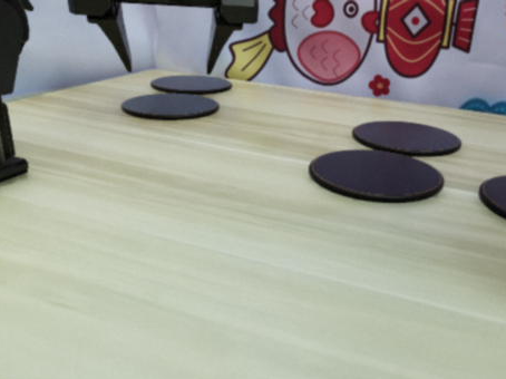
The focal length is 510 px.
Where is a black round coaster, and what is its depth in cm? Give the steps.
Location: (136, 107)
Endpoints: (121, 107), (219, 107)
Apparent span = 219 − 121 = 98 px
Physical span ≈ 10.9 cm
Depth = focal length × physical span / apparent span = 510 × 10.9 / 98 = 56.7 cm
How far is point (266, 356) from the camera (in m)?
0.22
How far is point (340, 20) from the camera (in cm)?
70.1
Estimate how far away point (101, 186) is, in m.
0.38
